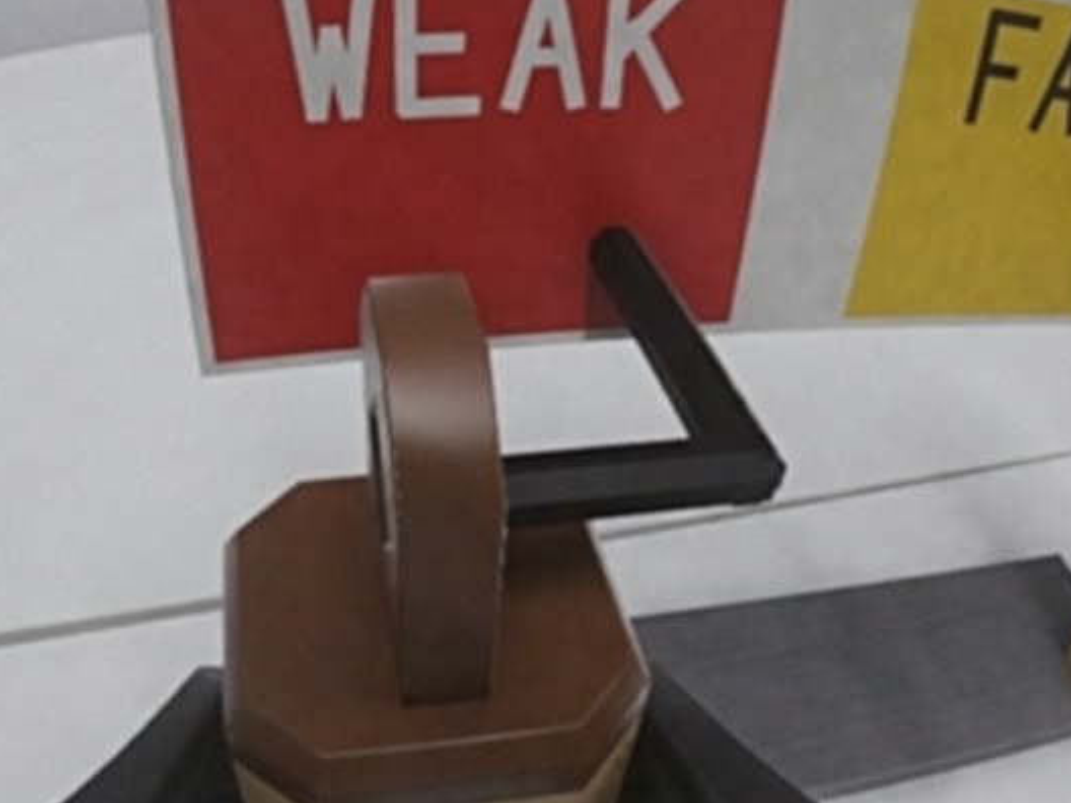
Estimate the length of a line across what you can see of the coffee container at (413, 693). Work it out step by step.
Actual size ≈ 3.9 cm
Edges: (229, 744), (634, 634)
Size in pixels = √((634 − 229)² + (744 − 634)²) = 420 px
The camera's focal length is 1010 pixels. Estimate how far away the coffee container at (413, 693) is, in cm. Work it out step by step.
Depth = focal length × actual size ÷ size in pixels = 1010 × 3.9 ÷ 420 = 9.4 cm
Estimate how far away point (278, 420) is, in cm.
32.3
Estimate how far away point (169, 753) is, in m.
0.094
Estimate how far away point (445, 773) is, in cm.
8.6
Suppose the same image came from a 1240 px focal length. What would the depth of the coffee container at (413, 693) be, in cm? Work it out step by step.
Depth = focal length × actual size ÷ size in pixels = 1240 × 3.9 ÷ 420 = 11.5 cm
